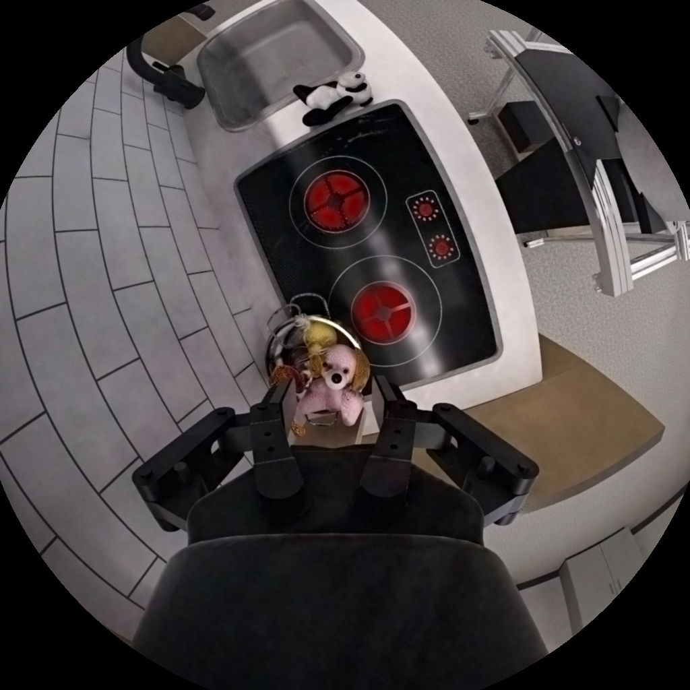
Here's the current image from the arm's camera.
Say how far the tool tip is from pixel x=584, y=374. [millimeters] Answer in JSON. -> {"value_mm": 269}
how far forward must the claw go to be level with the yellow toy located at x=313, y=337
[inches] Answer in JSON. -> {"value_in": 2.5}
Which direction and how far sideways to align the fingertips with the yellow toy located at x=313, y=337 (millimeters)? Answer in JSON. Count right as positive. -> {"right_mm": -17}
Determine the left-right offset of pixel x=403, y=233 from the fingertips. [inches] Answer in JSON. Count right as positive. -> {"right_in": 2.4}
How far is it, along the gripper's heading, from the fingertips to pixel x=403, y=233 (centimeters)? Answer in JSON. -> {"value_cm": 7.9}
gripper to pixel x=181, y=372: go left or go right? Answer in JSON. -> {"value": "left"}
